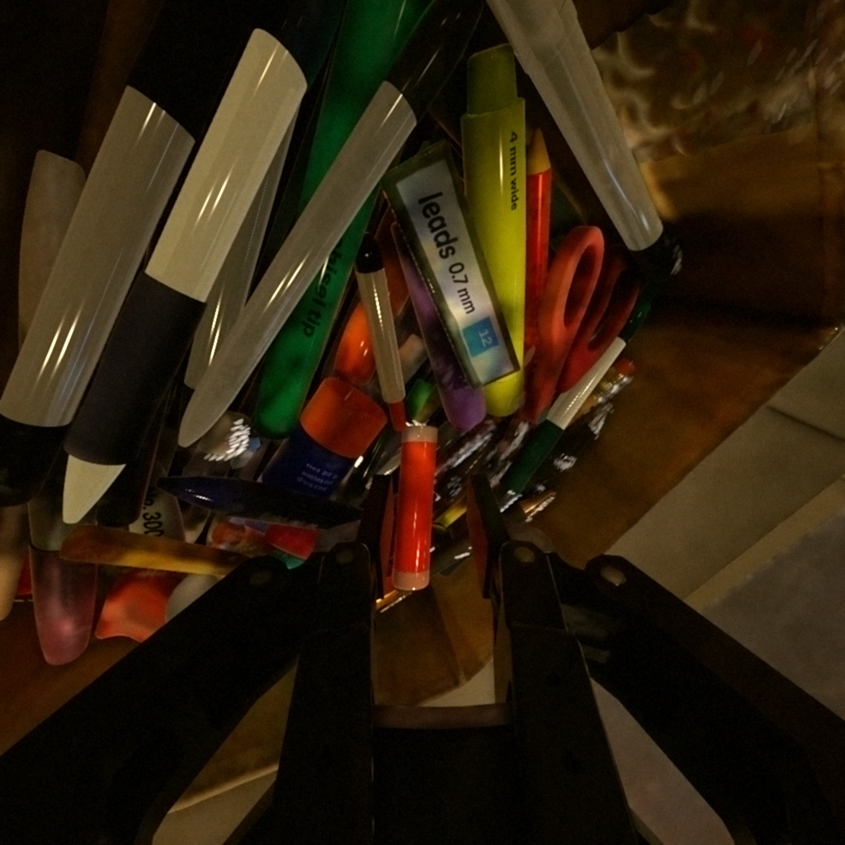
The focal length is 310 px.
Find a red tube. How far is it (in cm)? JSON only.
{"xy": [419, 515], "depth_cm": 13.0}
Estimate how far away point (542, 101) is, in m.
0.077
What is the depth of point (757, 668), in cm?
5.3
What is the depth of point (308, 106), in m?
0.080
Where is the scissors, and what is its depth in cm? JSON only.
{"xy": [566, 333], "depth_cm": 11.1}
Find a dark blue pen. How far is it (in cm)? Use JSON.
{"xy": [248, 503], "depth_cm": 8.5}
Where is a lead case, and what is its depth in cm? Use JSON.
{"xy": [424, 184], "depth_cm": 7.1}
